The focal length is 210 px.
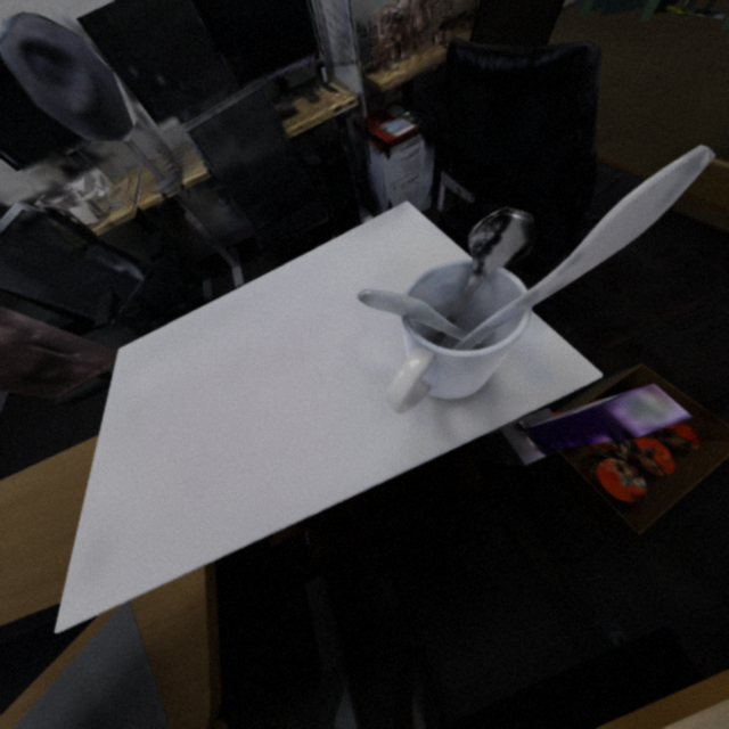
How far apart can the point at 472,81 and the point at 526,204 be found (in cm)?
39.0

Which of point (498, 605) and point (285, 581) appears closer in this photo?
point (498, 605)

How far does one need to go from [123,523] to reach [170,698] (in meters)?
0.47

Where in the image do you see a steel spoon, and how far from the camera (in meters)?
(492,234), 0.118 meters

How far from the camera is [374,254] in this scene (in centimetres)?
28.6

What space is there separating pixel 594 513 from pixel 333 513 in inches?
41.48

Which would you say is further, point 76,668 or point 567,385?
point 76,668

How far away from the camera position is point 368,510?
660 millimetres

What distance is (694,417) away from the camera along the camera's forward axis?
825 mm

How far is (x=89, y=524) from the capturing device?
0.22m

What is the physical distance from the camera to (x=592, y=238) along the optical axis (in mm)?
86

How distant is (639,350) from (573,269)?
1.64 metres

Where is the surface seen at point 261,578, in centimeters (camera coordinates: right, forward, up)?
(-49.4, 102.7, -102.3)

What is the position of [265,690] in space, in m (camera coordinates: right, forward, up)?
(-0.400, 0.871, -1.326)

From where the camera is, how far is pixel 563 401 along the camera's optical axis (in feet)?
3.50

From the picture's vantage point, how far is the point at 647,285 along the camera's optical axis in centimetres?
120.4

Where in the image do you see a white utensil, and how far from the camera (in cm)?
(624, 222), 8.2 cm

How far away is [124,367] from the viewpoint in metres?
0.31
